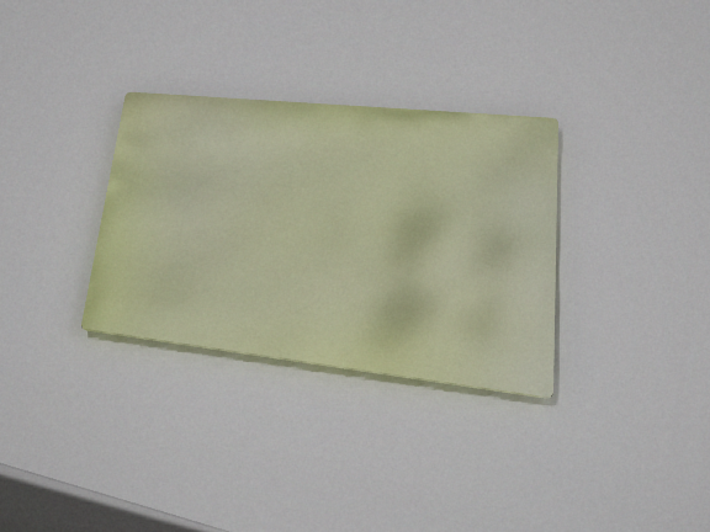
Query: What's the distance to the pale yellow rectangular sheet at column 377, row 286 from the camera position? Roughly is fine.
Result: Its depth is about 17 in.
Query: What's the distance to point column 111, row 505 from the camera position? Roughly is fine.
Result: 15 in from the camera.
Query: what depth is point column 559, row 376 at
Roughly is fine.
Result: 17 in, roughly.
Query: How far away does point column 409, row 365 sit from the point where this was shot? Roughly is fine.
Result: Looks like 16 in.
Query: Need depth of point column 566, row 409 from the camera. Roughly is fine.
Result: Point column 566, row 409 sits about 16 in away.
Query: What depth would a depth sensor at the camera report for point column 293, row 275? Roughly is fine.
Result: That's 17 in.
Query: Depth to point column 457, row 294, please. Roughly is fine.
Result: Depth: 17 in.
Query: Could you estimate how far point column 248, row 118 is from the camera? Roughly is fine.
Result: Roughly 18 in from the viewpoint.
